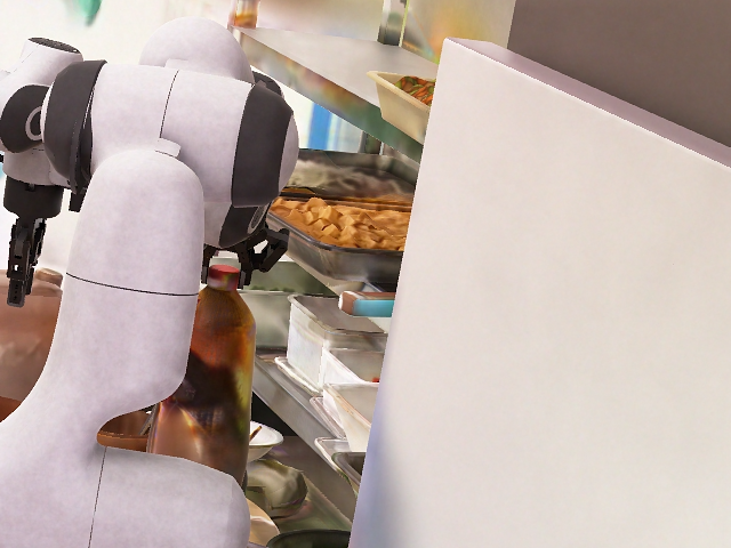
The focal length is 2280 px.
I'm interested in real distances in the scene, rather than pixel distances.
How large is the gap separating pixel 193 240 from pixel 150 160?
0.073 meters

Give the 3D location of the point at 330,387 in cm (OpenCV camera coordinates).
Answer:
(-4.4, 14.4, 289.2)

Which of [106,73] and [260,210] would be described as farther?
[260,210]

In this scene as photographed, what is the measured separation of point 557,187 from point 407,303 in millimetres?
216

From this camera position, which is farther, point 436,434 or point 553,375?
point 436,434

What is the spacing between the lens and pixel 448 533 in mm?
1482

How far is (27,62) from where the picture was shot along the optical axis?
9.244ft

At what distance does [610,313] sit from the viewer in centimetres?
131.4

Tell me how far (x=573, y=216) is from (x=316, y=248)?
151.3 centimetres

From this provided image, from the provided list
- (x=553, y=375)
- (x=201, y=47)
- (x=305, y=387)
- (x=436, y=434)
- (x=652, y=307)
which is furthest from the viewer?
(x=305, y=387)

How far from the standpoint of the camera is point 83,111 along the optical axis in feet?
6.212

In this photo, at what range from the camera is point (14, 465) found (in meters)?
1.838

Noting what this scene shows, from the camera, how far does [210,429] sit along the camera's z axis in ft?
8.484

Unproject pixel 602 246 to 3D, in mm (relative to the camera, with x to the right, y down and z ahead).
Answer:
(138, -16, 1327)

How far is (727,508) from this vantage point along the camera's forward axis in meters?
1.190

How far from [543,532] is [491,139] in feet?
0.861

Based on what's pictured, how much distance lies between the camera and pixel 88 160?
1893 mm
